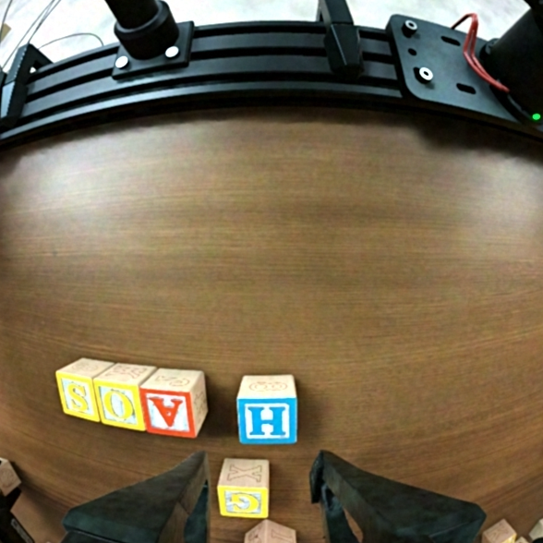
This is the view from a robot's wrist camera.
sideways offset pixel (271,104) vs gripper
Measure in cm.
0.6 to the right
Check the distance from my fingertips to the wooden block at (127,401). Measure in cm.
8.2
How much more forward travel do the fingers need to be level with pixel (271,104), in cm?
5.5
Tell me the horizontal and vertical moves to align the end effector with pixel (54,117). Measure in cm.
14.2 to the left, then 18.5 up
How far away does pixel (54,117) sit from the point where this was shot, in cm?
15.1
